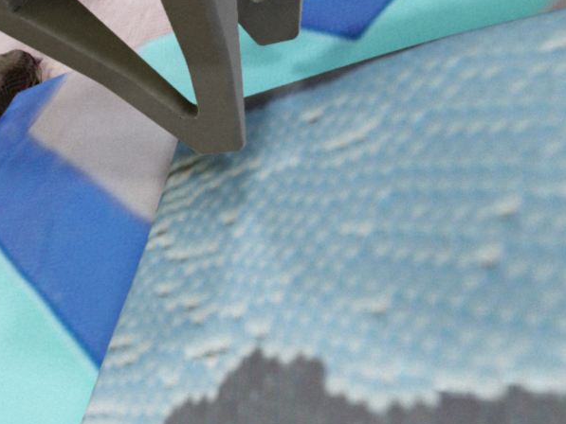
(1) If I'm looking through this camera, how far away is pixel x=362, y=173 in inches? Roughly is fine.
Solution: roughly 5 inches
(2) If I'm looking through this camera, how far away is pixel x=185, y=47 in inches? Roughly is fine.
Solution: roughly 4 inches
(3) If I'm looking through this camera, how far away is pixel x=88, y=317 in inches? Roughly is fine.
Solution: roughly 6 inches
